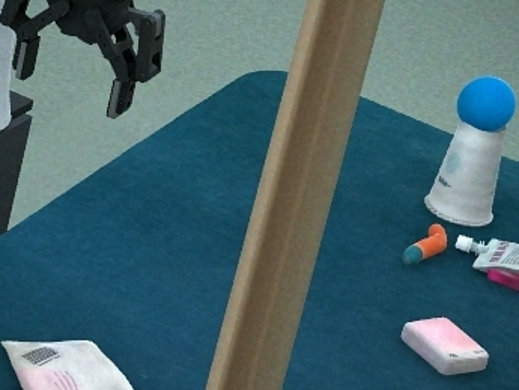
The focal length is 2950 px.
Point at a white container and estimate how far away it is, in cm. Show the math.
Position in the image: (452, 196)
Edge pixels: (456, 224), (471, 126)
Size in the image = sqrt((471 - 456)^2 + (224 - 126)^2) = 99 px
Actual size ≈ 11.0 cm
Distance from the camera = focal length * actual size / size in the image = 2950 * 11.0 / 99 = 327.8 cm
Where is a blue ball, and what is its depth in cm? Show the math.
Position in the image: (476, 104)
Edge pixels: (486, 76), (486, 130)
Size in the image = 130 - 76 = 54 px
Actual size ≈ 5.8 cm
Distance from the camera = focal length * actual size / size in the image = 2950 * 5.8 / 54 = 316.9 cm
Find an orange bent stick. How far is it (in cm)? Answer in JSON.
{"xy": [434, 243], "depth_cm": 310.1}
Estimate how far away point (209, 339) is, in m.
2.836
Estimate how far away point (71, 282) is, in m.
2.879
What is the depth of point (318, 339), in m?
2.884
